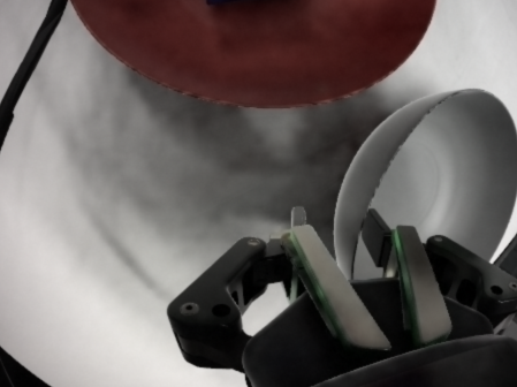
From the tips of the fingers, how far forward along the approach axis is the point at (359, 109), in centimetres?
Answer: 2.6 centimetres
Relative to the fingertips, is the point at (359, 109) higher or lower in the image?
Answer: higher
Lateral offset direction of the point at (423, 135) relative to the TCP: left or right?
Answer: right
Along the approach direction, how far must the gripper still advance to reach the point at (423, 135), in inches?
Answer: 1.5 inches
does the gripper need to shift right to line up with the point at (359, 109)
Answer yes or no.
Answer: yes
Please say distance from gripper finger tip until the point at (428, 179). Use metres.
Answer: 0.102 metres
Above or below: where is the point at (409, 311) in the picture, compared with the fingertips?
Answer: below
